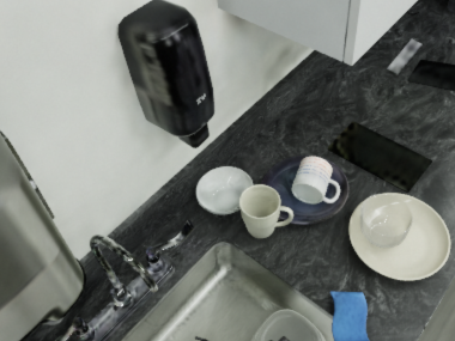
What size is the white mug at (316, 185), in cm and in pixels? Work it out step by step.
True span ~ 11.2 cm
Opposite edges: (311, 203), (325, 161)
Span in the image = sqrt((325 - 311)**2 + (203 - 161)**2) = 44 px
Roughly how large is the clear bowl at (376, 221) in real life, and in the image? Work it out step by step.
True span ~ 12.3 cm
Opposite edges: (386, 193), (386, 247)
Span in the image = 247 - 193 = 54 px
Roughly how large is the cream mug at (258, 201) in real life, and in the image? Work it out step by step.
True span ~ 10.9 cm
Opposite edges: (249, 186), (274, 227)
Span in the image = sqrt((274 - 249)**2 + (227 - 186)**2) = 48 px
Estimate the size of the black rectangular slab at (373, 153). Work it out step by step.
True span ~ 24.2 cm
Opposite edges: (338, 136), (420, 177)
Span in the image = sqrt((420 - 338)**2 + (177 - 136)**2) = 92 px
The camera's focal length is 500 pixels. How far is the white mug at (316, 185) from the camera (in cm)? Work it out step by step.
Distance = focal length * true span / span in the image = 500 * 11.2 / 44 = 127.3 cm
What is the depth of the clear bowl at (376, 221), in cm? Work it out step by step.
Distance = focal length * true span / span in the image = 500 * 12.3 / 54 = 113.9 cm
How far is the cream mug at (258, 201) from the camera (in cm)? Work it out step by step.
Distance = focal length * true span / span in the image = 500 * 10.9 / 48 = 113.5 cm
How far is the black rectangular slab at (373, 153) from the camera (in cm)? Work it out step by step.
Distance = focal length * true span / span in the image = 500 * 24.2 / 92 = 131.5 cm
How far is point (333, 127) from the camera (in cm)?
143.4
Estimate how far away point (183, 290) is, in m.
1.185
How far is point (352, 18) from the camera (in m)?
0.847
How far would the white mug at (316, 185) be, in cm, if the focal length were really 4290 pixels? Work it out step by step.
Distance = focal length * true span / span in the image = 4290 * 11.2 / 44 = 1092.0 cm
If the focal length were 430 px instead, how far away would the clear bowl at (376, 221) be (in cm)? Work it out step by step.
Distance = focal length * true span / span in the image = 430 * 12.3 / 54 = 97.9 cm
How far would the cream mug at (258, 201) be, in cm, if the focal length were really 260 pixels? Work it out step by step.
Distance = focal length * true span / span in the image = 260 * 10.9 / 48 = 59.0 cm
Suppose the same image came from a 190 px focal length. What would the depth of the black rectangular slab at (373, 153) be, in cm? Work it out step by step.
Distance = focal length * true span / span in the image = 190 * 24.2 / 92 = 50.0 cm
